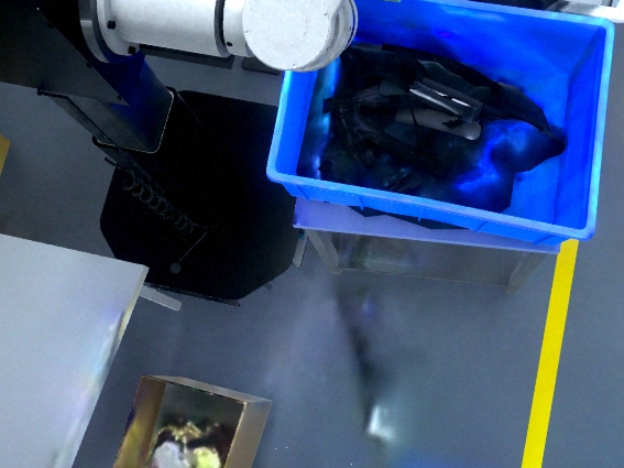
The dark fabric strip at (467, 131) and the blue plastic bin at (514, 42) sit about 0.20 m from each other.
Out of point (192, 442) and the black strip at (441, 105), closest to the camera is the black strip at (441, 105).
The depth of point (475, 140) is 1.48 m.
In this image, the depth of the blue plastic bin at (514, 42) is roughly 1.48 m.
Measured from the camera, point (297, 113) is 1.53 m away.
